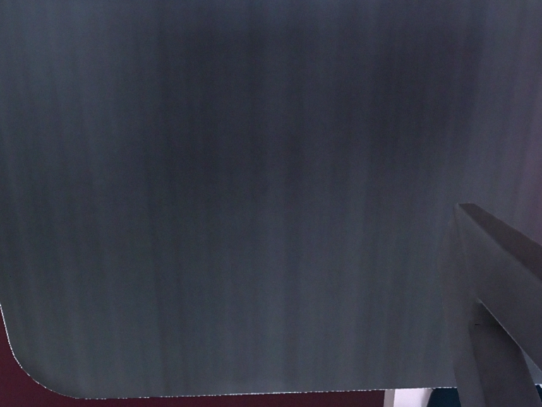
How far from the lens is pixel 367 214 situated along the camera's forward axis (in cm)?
22.5

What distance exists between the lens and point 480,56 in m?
0.20

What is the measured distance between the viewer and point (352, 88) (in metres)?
0.21

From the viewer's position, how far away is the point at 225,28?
197mm

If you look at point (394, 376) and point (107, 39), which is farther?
point (394, 376)

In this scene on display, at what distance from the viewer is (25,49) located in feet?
0.65

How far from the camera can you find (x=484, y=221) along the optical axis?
7.1 cm

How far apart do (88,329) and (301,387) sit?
10.6cm

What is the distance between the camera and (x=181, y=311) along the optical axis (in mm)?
242

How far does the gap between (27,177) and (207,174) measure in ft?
0.25

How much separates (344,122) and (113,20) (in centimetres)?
9.7

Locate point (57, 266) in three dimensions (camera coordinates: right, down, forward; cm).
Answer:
(-9.5, 2.8, 23.2)

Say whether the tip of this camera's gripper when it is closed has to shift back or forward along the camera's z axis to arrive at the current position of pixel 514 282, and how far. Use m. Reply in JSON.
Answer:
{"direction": "back", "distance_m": 0.024}

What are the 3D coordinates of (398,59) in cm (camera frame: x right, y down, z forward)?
(4.9, -5.6, 20.2)

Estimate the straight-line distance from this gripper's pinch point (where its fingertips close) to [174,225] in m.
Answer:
0.14

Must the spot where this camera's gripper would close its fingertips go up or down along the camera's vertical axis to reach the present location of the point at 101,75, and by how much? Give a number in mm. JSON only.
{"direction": "up", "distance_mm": 54}

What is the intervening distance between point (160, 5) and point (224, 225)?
92mm

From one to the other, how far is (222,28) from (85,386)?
182 millimetres

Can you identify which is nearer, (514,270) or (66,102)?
(514,270)

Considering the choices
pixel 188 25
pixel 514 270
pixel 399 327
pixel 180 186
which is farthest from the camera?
pixel 399 327

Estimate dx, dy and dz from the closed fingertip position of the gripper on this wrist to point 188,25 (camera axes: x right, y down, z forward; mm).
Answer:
(-16, -72, 113)

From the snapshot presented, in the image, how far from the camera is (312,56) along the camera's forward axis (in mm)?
201

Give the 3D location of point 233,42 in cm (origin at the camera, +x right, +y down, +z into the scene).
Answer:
(-1.4, -6.1, 19.9)

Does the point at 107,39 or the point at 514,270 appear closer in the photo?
the point at 514,270

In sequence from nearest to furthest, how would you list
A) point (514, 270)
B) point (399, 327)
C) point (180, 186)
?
point (514, 270), point (180, 186), point (399, 327)

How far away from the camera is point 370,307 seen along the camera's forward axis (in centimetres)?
24.2
